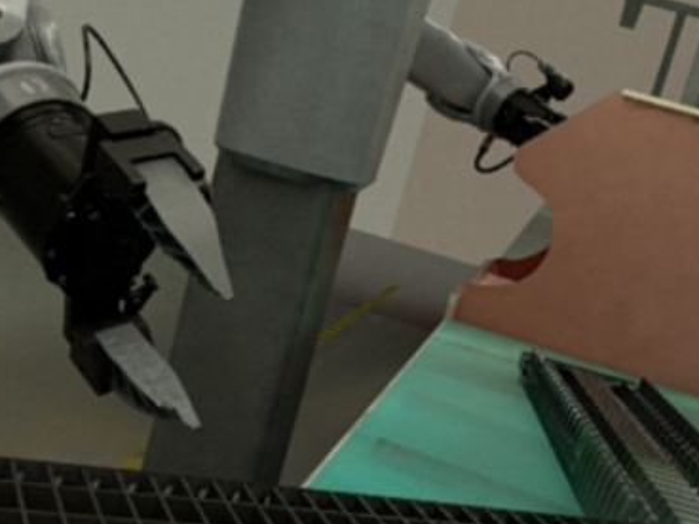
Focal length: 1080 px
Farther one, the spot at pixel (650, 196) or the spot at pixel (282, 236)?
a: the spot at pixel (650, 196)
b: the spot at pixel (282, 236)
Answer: a
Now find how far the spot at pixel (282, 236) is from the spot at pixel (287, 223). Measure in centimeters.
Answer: 1.1 cm
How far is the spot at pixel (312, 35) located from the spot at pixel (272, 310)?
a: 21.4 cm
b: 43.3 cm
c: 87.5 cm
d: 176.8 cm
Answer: a
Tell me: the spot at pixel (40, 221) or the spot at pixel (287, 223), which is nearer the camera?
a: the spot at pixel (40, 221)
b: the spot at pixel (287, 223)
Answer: a
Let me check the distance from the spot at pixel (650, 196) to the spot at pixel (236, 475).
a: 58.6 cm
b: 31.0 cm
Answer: a
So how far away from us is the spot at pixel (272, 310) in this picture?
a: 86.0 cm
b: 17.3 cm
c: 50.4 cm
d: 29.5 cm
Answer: a
